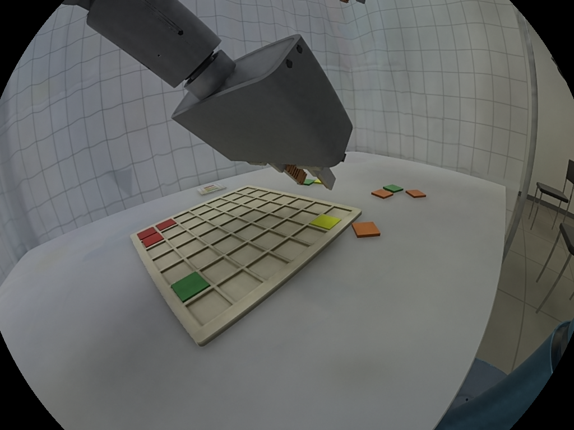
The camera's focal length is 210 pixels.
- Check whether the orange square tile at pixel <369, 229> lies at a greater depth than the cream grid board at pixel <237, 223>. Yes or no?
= no
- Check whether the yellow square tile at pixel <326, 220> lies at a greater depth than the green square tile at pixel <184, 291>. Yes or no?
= yes
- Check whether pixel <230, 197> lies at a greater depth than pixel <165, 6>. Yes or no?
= yes
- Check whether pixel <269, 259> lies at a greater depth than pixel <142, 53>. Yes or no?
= yes
